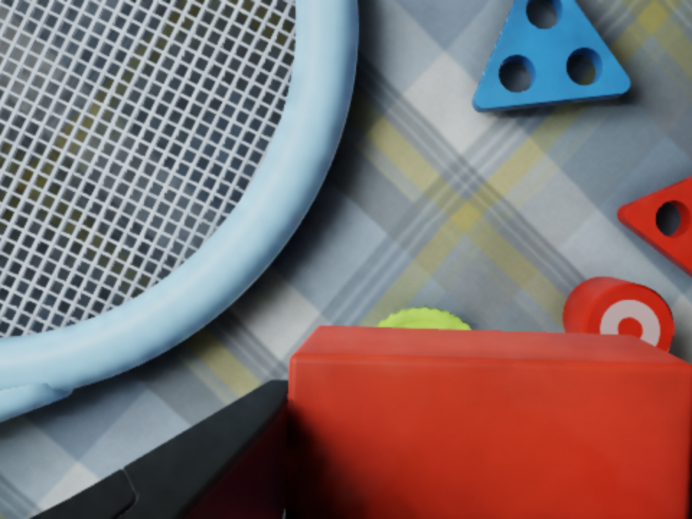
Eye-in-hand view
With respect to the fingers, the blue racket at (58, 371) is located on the left.
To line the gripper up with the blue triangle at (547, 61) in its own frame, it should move 33 millimeters right and 50 millimeters up.
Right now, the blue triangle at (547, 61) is 143 millimeters from the gripper tips.
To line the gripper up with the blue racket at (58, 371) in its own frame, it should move 117 millimeters left and 37 millimeters down.
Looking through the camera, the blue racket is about 205 millimeters away.
